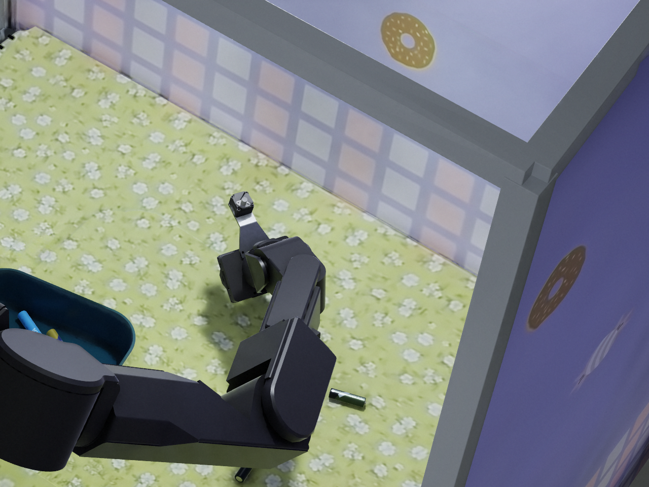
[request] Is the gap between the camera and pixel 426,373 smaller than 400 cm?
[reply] Yep
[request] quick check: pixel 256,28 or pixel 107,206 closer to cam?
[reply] pixel 256,28
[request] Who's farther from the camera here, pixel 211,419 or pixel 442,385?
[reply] pixel 442,385
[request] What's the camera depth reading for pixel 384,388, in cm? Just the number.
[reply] 258
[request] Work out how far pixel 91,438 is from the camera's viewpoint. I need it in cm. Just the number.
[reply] 199
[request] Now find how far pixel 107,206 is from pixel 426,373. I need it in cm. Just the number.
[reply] 53
